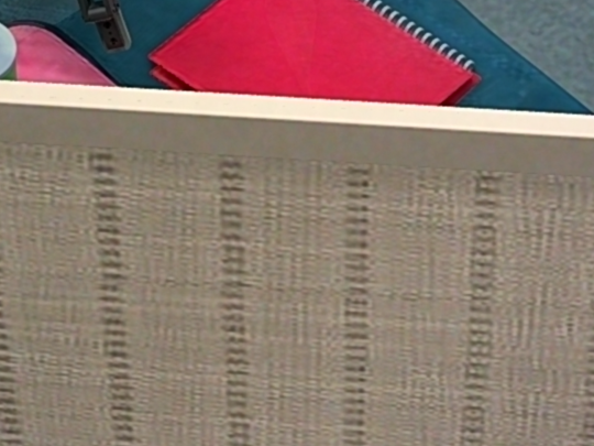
camera range to point (399, 436)	2.19 meters
point (80, 396) ↔ point (121, 22) distance	0.90 meters
depth reading for point (69, 192)	2.03 meters
depth to point (411, 175)	1.99 meters
point (399, 436) / point (411, 175) distance	0.25 meters
